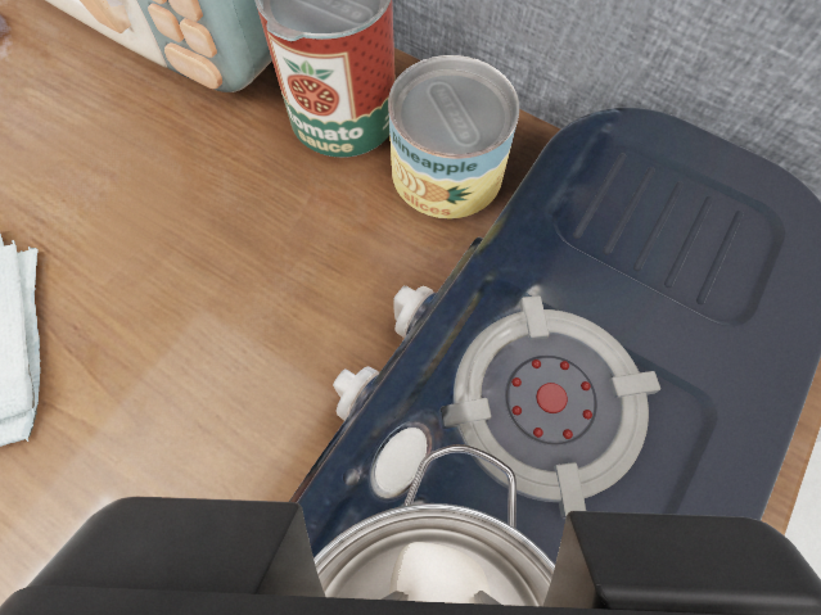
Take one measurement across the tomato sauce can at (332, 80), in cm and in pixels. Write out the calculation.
True size ≈ 6.1 cm
Endpoints: (280, 86), (394, 75)
Apparent size = √((394 - 280)² + (86 - 75)²) = 115 px
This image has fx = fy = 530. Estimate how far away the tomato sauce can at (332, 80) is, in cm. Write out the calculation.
Distance from the camera = focal length × true size / apparent size = 530 × 6.1 / 115 = 28.1 cm
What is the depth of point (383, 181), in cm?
31.2
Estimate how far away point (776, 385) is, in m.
0.226
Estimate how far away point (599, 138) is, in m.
0.273
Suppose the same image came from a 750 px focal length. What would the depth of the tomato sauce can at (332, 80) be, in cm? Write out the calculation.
Distance from the camera = focal length × true size / apparent size = 750 × 6.1 / 115 = 39.8 cm
